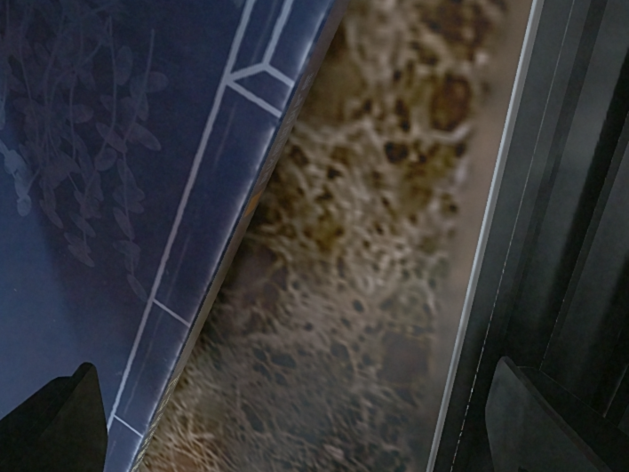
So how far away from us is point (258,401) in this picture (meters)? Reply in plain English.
I'd estimate 0.129 m.
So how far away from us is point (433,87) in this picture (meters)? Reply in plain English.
I'd estimate 0.077 m.
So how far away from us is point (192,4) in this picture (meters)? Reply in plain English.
I'd estimate 0.078 m.
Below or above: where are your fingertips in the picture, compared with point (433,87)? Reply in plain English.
The fingertips appear below point (433,87) in the picture.
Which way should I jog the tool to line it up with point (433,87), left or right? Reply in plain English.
Looks like right.
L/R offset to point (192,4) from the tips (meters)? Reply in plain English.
Close to 0.016 m to the left.
